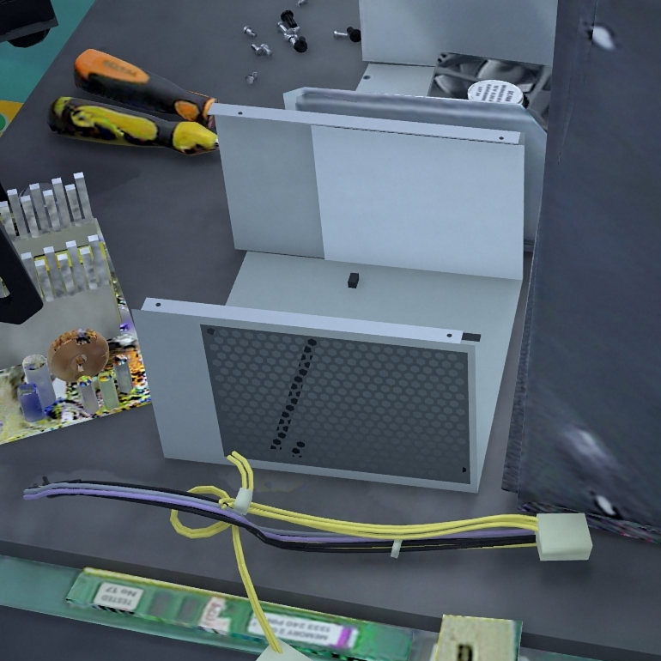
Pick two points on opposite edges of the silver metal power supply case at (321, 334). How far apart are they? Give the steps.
Actual size ≈ 16.6 cm
Endpoints: (306, 473), (347, 116)
Size in the image = √((347 − 306)² + (473 − 116)²) = 359 px
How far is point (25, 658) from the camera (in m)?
0.631
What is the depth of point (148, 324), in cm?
64.2
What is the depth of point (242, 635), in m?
0.643
